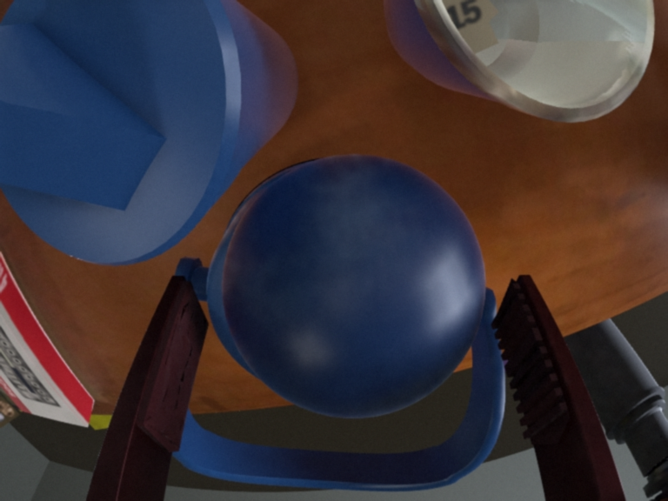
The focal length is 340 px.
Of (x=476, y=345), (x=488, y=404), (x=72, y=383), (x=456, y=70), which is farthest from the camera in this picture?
(x=72, y=383)

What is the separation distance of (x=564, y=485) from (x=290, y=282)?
0.271ft

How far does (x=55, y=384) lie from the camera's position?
22.7 centimetres

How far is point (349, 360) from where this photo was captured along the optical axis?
0.073 m

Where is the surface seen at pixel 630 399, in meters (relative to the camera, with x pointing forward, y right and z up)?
(0.453, 0.584, -0.294)

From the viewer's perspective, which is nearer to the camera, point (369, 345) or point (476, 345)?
point (369, 345)

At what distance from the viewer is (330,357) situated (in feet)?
0.241

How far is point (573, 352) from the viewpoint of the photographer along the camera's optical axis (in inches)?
25.18

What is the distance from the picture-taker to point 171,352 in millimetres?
75

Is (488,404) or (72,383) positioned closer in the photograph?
(488,404)

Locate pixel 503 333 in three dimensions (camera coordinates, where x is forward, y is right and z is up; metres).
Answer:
(0.095, 0.052, -0.026)

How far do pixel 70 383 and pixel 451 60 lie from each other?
15.09 inches

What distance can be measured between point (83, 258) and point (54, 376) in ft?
0.937

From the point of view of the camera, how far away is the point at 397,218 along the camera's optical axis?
0.076 metres

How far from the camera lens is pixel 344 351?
0.072 meters

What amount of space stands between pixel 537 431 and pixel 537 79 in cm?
10.7

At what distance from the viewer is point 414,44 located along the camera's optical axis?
0.082 m
